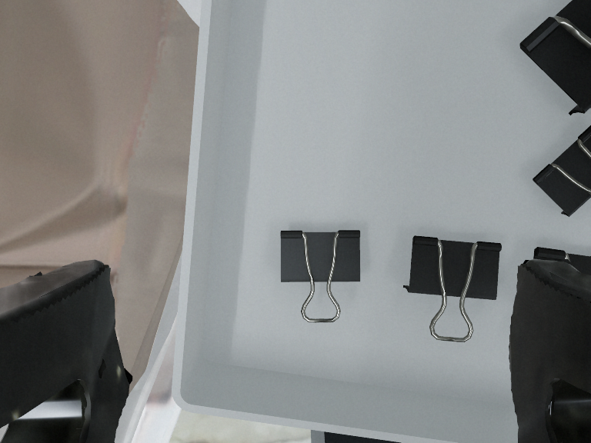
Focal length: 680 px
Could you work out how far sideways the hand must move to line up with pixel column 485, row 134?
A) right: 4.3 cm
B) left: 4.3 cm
A) right: 4.3 cm
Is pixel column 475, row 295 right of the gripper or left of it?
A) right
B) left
A) right
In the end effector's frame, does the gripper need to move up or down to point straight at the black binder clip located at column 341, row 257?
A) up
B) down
B) down
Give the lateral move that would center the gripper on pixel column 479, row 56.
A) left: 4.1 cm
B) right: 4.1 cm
B) right: 4.1 cm
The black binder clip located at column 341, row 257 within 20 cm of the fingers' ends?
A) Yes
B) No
A) Yes
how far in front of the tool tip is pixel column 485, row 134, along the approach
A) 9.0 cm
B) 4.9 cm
A) 9.0 cm
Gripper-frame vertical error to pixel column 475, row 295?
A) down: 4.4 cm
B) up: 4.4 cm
A) down: 4.4 cm
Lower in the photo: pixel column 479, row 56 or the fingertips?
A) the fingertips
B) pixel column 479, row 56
A) the fingertips
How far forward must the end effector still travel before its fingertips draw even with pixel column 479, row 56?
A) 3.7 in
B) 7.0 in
A) 3.7 in
